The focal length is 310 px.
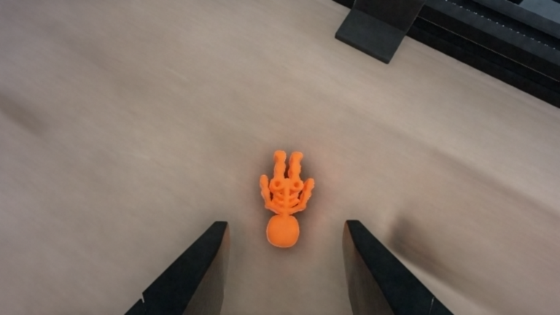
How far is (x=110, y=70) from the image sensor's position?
13.9cm

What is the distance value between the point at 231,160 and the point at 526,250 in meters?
0.12

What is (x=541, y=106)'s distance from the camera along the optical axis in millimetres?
134

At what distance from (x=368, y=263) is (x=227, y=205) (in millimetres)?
64

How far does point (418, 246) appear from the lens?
0.12m

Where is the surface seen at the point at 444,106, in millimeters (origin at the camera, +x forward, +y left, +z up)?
(134, -72, 22)

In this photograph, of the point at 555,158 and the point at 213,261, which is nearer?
the point at 213,261

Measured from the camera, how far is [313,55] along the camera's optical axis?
141mm

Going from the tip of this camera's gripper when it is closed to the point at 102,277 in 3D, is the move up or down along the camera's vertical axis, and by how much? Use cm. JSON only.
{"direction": "down", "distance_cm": 2.1}

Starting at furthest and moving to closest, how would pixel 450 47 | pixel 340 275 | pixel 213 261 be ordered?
pixel 450 47 > pixel 340 275 > pixel 213 261

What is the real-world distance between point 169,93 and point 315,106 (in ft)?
0.21

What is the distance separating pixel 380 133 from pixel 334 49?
0.04m

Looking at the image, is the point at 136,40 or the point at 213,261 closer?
the point at 213,261

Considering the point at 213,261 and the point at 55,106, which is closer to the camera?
the point at 213,261

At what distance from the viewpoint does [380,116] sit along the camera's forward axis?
133 mm

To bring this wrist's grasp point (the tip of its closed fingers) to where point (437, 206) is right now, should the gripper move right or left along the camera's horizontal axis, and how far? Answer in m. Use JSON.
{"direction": "right", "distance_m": 0.061}

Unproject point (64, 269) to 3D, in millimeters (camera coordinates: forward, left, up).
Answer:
(115, 81, -42)

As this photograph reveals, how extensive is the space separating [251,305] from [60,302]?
70 millimetres

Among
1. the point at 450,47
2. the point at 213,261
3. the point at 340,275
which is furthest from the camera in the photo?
the point at 450,47

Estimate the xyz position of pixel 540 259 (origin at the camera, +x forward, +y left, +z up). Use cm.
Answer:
(11.6, -9.9, -3.8)

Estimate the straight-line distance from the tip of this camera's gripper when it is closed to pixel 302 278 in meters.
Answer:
0.03

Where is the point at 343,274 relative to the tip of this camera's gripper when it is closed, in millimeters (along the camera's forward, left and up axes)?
(17, -23, -20)

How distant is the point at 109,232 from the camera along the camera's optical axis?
119mm

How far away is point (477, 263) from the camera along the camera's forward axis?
11.6cm

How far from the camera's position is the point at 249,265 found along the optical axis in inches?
4.54

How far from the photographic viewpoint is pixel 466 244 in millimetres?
118

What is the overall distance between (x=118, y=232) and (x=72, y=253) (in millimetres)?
18
